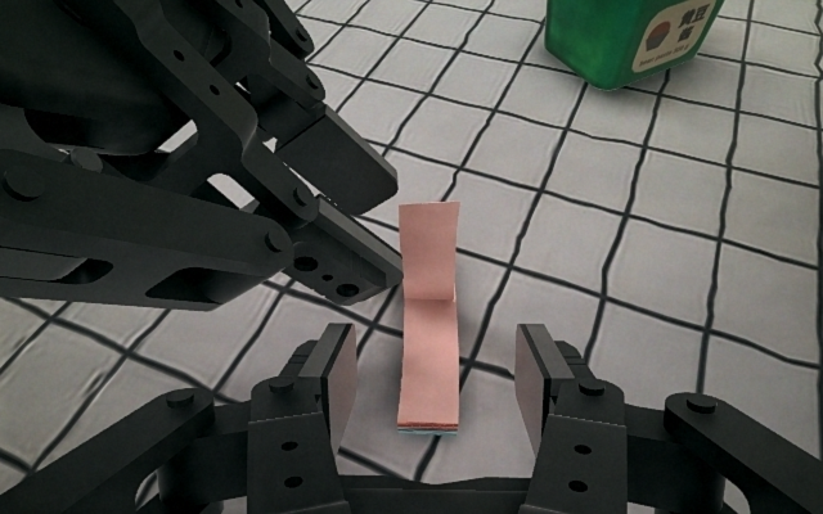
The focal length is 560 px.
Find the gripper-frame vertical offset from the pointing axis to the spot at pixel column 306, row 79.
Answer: You'd move 7.6 cm up.
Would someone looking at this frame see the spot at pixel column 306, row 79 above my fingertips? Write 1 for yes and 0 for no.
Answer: 1.
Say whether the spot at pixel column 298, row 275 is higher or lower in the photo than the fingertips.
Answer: In the photo, the spot at pixel column 298, row 275 appears higher than the fingertips.
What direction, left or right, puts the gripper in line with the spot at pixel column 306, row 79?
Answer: Going by the photo, left.
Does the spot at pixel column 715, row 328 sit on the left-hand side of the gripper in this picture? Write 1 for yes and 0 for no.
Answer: 0
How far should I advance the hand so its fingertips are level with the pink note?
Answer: 5.2 cm.
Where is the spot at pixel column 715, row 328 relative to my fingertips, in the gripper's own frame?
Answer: Move 10.4 cm right, 1.0 cm down and 5.9 cm forward.
